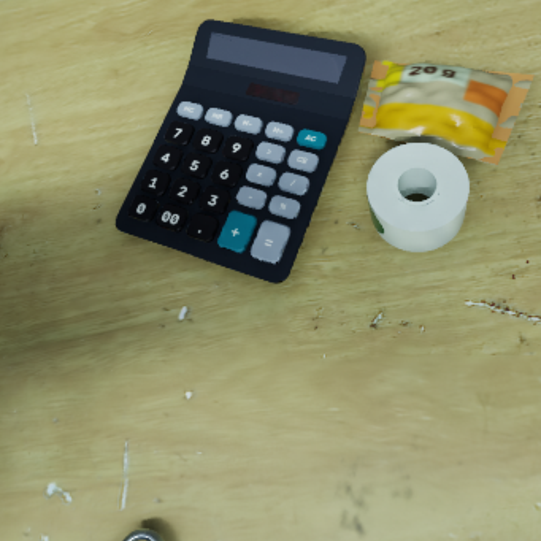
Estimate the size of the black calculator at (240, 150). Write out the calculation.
True size ≈ 15.2 cm
Edge pixels: (198, 256), (288, 31)
Size in the image = √((288 − 198)² + (256 − 31)²) = 242 px
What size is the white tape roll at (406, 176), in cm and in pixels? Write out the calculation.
True size ≈ 5.9 cm
Edge pixels: (418, 142), (418, 252)
Size in the image = 252 − 142 = 110 px
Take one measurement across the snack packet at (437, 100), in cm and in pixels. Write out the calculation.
True size ≈ 9.1 cm
Edge pixels: (368, 84), (515, 120)
Size in the image = √((515 − 368)² + (120 − 84)²) = 151 px
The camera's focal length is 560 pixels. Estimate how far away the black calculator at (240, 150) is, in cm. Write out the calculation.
Depth = focal length × true size ÷ size in the image = 560 × 15.2 ÷ 242 = 35.2 cm
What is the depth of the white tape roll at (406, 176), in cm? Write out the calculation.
Depth = focal length × true size ÷ size in the image = 560 × 5.9 ÷ 110 = 30.0 cm
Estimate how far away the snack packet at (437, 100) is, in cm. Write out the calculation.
Depth = focal length × true size ÷ size in the image = 560 × 9.1 ÷ 151 = 33.7 cm
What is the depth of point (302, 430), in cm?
28.3
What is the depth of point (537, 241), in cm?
29.8
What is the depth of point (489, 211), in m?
0.311
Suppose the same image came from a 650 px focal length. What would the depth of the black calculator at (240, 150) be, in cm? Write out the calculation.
Depth = focal length × true size ÷ size in the image = 650 × 15.2 ÷ 242 = 40.8 cm
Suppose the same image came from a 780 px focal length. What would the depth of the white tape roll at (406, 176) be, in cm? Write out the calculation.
Depth = focal length × true size ÷ size in the image = 780 × 5.9 ÷ 110 = 41.8 cm
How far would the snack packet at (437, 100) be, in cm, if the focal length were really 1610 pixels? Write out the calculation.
Depth = focal length × true size ÷ size in the image = 1610 × 9.1 ÷ 151 = 97.0 cm
